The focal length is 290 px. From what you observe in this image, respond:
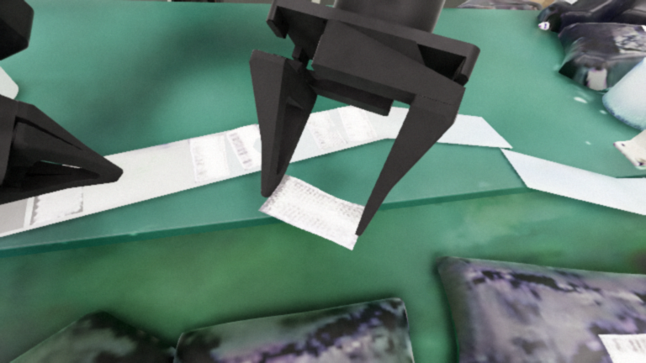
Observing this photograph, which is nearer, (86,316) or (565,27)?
(86,316)

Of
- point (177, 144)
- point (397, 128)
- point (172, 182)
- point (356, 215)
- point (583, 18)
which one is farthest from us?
point (583, 18)

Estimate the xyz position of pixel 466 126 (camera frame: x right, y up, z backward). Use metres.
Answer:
(0.175, 0.067, -0.351)

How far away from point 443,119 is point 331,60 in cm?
5.7

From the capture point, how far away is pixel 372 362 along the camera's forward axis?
0.587 feet

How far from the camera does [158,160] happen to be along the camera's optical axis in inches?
10.82

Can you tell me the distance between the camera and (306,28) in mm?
153

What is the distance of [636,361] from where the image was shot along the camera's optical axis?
0.186m

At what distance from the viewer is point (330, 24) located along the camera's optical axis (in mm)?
133

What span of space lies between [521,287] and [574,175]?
18.9 cm

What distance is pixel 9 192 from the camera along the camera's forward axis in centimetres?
20.2

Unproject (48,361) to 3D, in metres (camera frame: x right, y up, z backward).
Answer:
(-0.158, -0.104, -0.166)

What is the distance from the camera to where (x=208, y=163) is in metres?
0.277

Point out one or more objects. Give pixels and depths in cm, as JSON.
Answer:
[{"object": "long empty backing paper", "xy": [615, 196], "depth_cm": 30.9}, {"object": "white label backing strip", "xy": [145, 181], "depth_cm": 26.0}]

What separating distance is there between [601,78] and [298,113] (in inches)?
19.35

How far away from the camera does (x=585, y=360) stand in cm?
18.5

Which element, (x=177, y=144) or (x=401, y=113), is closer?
(x=177, y=144)

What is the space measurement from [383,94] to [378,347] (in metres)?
0.158
